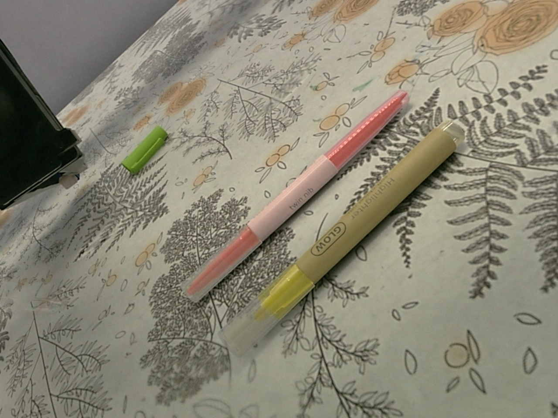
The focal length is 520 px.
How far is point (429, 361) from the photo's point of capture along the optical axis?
0.501 feet

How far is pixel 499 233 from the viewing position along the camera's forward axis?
0.167 m

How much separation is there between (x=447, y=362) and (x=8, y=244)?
1.488 ft

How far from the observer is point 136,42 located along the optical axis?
2.494ft

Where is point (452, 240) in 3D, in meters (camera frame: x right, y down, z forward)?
(0.059, 0.011, 0.176)

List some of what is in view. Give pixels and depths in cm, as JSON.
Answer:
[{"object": "green pen cap", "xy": [141, 154], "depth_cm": 40.2}, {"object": "yellow pen", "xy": [365, 214], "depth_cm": 19.6}, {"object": "yellow cylinder", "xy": [273, 300], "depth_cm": 19.4}, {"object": "pink cylinder", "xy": [229, 256], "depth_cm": 23.5}]

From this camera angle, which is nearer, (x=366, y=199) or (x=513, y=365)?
(x=513, y=365)

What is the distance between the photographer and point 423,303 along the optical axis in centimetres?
16.7

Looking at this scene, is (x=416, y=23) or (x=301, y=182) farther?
(x=416, y=23)

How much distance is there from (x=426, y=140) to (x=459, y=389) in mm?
95

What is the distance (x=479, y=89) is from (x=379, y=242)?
8.2 centimetres

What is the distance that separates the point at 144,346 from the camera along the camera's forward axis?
0.803 ft

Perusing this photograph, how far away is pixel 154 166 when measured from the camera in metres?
0.390

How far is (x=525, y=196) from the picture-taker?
6.69 inches

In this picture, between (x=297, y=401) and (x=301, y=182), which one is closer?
(x=297, y=401)

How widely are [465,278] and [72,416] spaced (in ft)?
0.622

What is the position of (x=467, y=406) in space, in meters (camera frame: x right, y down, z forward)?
(0.050, 0.052, 0.138)

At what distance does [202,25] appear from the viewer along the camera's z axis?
586 millimetres
